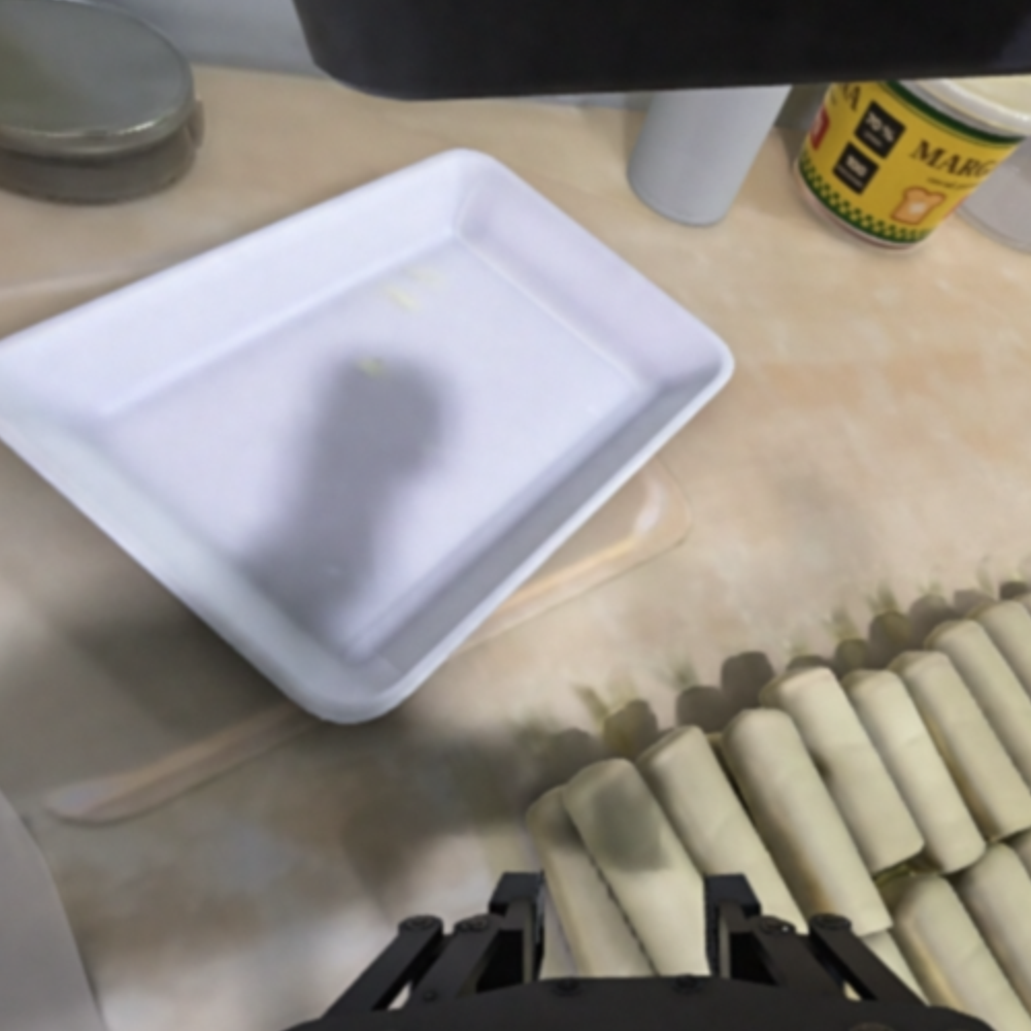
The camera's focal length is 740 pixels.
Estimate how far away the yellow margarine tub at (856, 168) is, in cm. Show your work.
Actual span ≈ 10.8 cm
Edge pixels: (811, 128), (964, 197)
Span in the image = √((964 - 811)² + (197 - 128)²) = 168 px
Distance from the camera = focal length · actual span / span in the image = 740 · 10.8 / 168 = 47.6 cm
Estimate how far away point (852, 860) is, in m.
0.221
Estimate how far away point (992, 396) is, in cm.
45.5
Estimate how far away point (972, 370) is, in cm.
46.3
